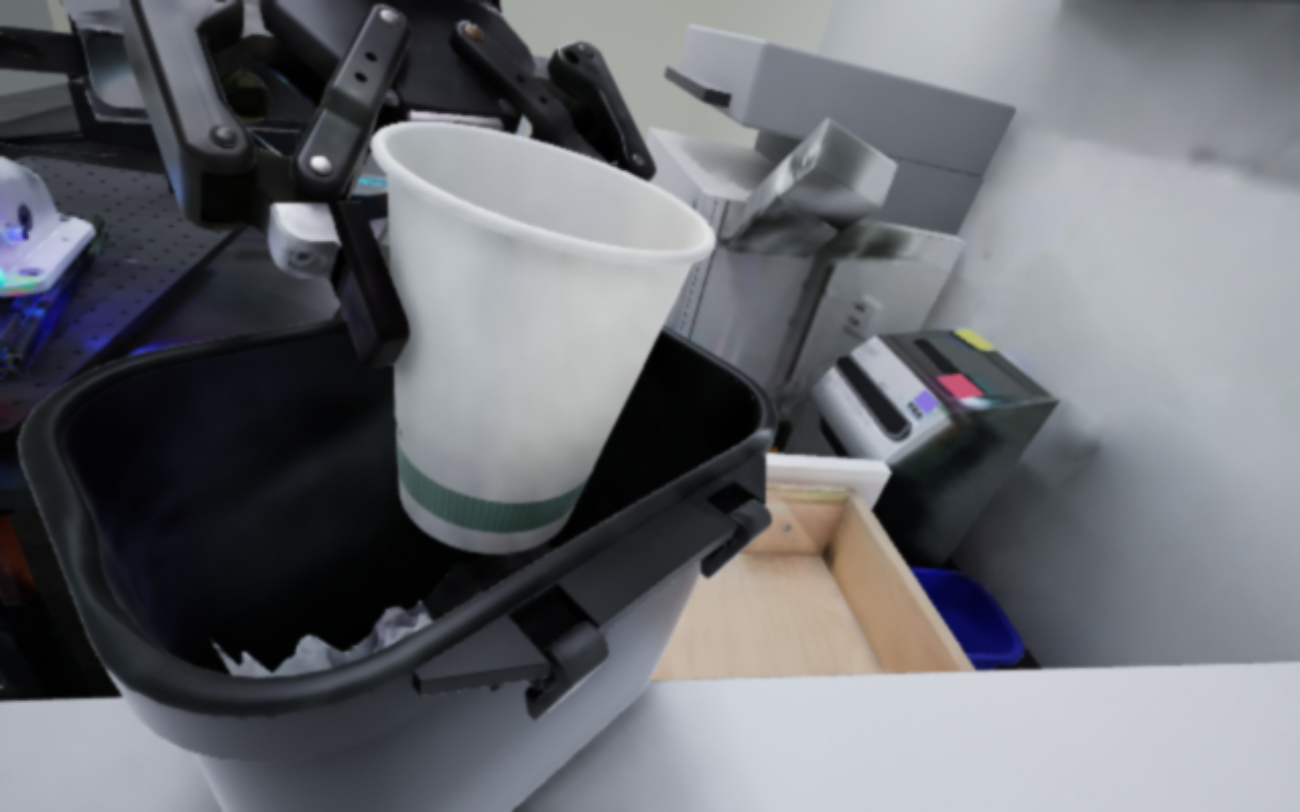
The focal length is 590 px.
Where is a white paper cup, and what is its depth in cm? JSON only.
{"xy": [482, 287], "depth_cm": 12.7}
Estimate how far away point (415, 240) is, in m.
0.130
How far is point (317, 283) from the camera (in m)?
0.719
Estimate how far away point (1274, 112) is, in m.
1.000
